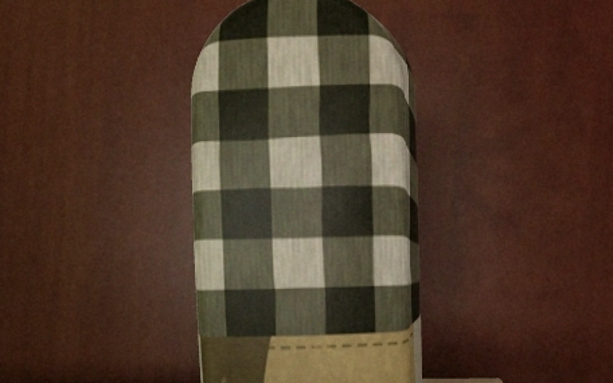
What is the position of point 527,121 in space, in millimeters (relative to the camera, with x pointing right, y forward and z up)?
(128, 344, 40)

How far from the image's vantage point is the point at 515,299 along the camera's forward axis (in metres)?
0.339

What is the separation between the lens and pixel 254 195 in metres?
0.154

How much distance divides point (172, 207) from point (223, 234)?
0.217 m

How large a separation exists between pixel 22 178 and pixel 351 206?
29.2 centimetres

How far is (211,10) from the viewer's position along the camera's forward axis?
36.8 cm

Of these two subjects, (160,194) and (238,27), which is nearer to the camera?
(238,27)

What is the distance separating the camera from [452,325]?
1.121 feet

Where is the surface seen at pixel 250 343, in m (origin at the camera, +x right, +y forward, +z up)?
(-0.015, 0.154, -0.040)

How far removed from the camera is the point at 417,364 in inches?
6.33

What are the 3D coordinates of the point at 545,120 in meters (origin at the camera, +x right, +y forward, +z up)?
(0.137, 0.343, 0.041)

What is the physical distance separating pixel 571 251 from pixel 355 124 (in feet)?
0.774

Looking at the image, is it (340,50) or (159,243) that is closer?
(340,50)

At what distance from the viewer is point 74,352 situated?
36.6 cm

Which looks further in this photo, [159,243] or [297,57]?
[159,243]

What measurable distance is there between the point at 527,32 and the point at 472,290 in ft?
0.498

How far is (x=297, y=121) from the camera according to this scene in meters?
0.155

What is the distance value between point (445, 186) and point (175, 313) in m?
0.179

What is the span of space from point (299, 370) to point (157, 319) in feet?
0.751

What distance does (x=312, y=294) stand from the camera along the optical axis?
0.153m

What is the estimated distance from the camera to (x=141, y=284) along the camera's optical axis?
364mm
